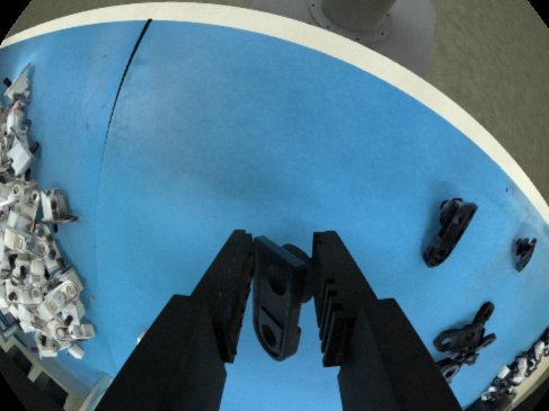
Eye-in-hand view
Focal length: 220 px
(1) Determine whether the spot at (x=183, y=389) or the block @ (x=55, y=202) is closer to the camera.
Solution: The spot at (x=183, y=389)
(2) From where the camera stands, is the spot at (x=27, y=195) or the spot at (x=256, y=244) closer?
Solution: The spot at (x=256, y=244)
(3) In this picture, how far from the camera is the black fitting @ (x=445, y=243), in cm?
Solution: 9.5cm
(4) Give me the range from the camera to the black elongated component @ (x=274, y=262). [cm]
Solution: 6.1cm
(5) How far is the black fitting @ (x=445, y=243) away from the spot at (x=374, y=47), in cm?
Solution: 62.1cm
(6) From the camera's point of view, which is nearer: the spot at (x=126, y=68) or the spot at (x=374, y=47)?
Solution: The spot at (x=126, y=68)
